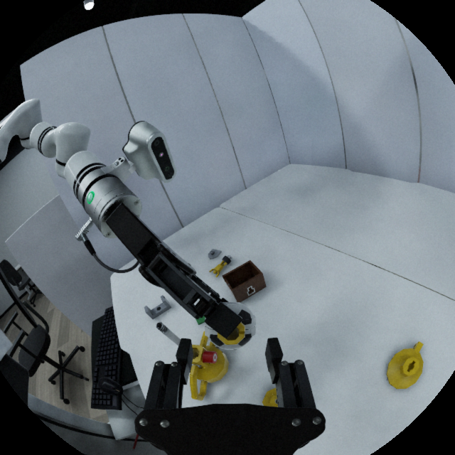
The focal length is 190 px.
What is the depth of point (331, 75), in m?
0.555
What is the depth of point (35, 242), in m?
0.606
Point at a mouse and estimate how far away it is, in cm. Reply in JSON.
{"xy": [111, 387], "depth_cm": 29.2}
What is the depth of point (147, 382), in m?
0.270
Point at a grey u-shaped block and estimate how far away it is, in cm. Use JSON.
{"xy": [166, 306], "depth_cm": 43.6}
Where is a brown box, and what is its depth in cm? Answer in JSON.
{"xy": [250, 276], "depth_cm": 45.4}
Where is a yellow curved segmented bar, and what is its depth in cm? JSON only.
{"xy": [195, 395], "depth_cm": 20.9}
